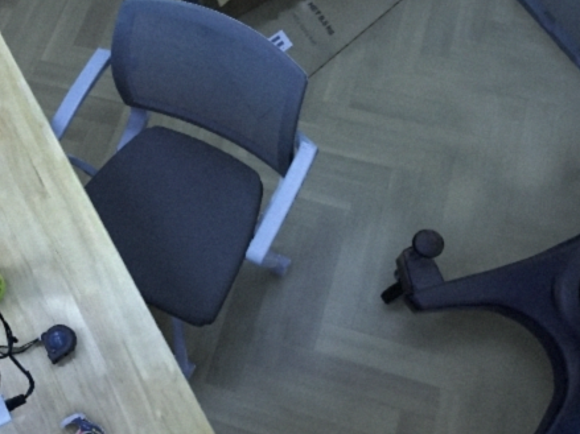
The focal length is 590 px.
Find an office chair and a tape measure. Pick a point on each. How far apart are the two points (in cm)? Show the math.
Office chair: pixel (160, 231), depth ~ 145.9 cm
Tape measure: pixel (66, 343), depth ~ 112.2 cm
Gap in the image plane ~ 27.3 cm
Depth gap = 145.9 - 112.2 = 33.7 cm
Distance = sqrt(gap in the image plane**2 + depth gap**2) = sqrt(27.3**2 + 33.7**2) = 43.4 cm
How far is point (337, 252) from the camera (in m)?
1.89
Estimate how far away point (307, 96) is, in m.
2.08
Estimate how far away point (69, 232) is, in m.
1.23
